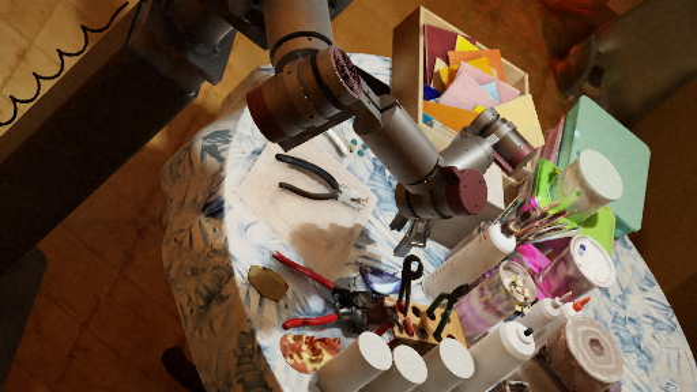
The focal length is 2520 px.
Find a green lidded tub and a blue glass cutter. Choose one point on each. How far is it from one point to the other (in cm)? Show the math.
Green lidded tub: at (595, 177), depth: about 463.0 cm
Blue glass cutter: at (388, 282), depth: about 447.7 cm
Gap in the image plane: about 42.7 cm
Depth gap = 463.0 - 447.7 = 15.3 cm
Total distance = sqrt(gap in the image plane^2 + depth gap^2) = sqrt(42.7^2 + 15.3^2) = 45.4 cm
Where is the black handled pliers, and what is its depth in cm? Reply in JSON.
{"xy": [346, 199], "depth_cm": 453.9}
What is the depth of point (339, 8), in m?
4.04
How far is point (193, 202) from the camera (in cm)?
438.7
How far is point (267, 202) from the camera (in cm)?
440.1
